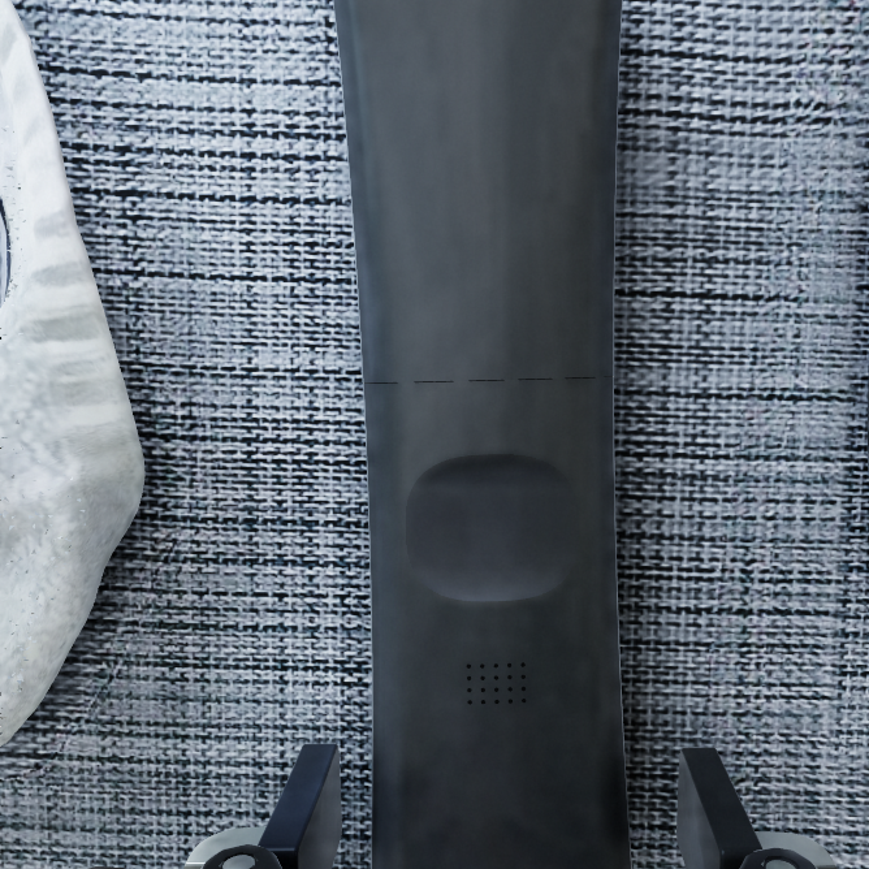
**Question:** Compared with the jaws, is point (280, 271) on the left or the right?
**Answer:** left

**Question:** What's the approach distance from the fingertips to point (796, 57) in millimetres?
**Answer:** approximately 15 mm

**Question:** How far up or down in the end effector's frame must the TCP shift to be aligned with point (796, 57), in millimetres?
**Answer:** up by 146 mm

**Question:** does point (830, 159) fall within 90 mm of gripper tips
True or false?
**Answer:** false

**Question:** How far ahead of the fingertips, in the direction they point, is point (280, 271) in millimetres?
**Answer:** approximately 11 mm

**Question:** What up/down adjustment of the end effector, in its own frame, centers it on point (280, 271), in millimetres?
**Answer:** up by 104 mm

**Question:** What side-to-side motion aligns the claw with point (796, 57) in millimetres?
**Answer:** right by 57 mm

